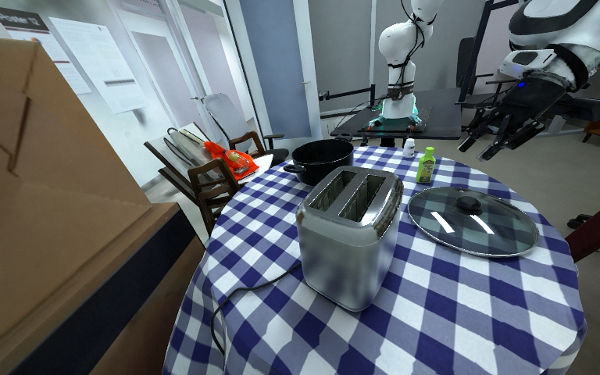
- Could you estimate how far the green bottle located at 426,166 is from the camera?
- approx. 58.2 cm
- camera-to-office chair located at 230,118 minus camera-to-silver toaster located at 351,255?
- approx. 155.1 cm
- What's farther from the viewpoint: the point at 72,288 or the point at 591,201?
- the point at 591,201
- What depth does the camera see the point at 47,169 at?
- approx. 47.3 cm
- Is the point at 308,224 less than 10 cm away from where the picture was taken?
- no
- What distance separates the silver toaster located at 351,255 from the point at 308,224?
- approx. 8.0 cm
- Where along the depth axis is the point at 342,145, counting from the camera?
- approx. 79.3 cm
- Pick the nearer of the point at 592,248 and the point at 112,326.
- the point at 112,326
